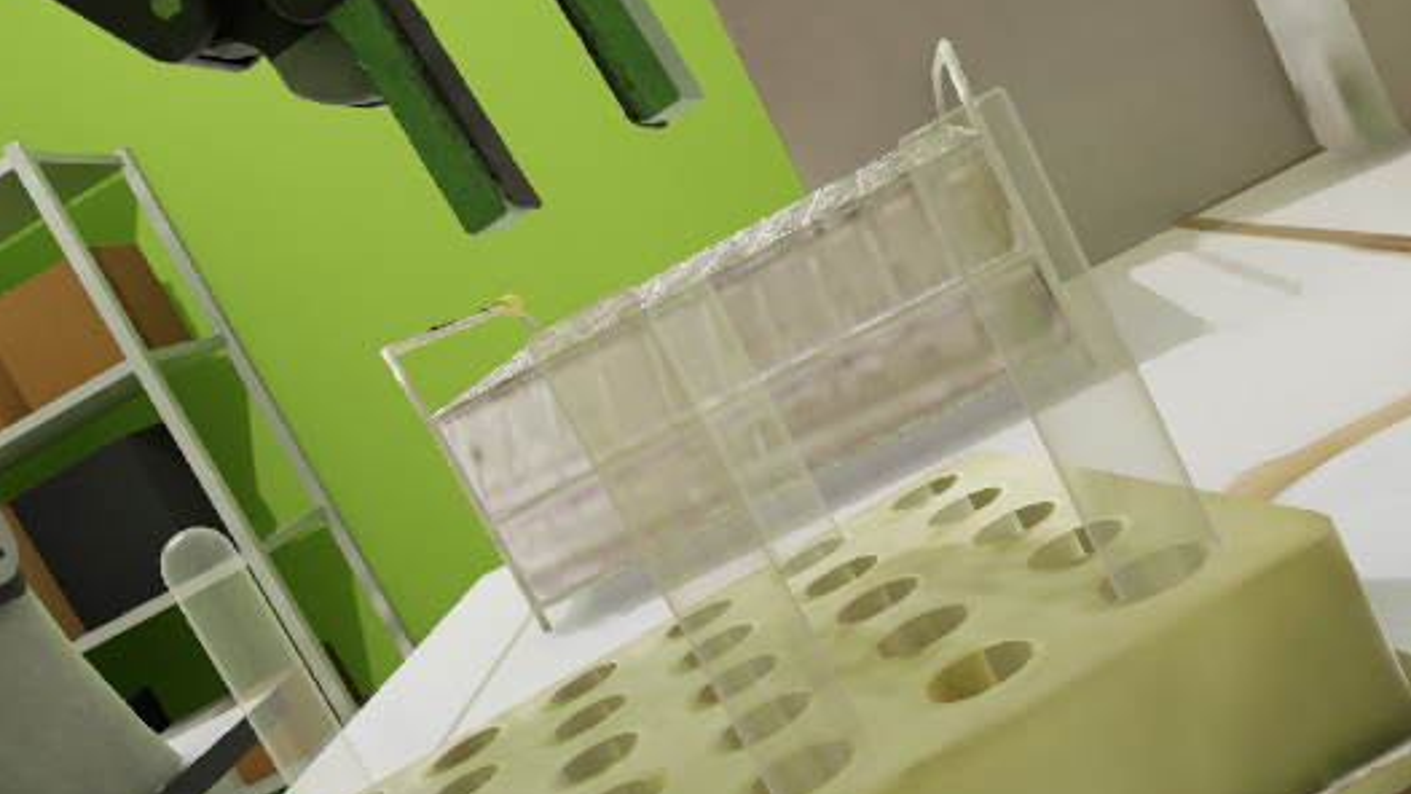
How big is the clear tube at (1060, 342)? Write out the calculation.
True size: about 5.1 cm
Endpoints: (948, 112), (1178, 584)
Apparent size = sqrt((1178 - 948)^2 + (584 - 112)^2) = 525 px
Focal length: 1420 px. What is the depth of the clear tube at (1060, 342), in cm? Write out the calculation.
Distance from the camera = focal length * true size / apparent size = 1420 * 5.1 / 525 = 13.8 cm
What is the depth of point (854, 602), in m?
0.194
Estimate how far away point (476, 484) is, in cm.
41.2
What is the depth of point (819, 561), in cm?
22.4
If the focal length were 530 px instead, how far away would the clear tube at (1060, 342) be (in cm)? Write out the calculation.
Distance from the camera = focal length * true size / apparent size = 530 * 5.1 / 525 = 5.1 cm
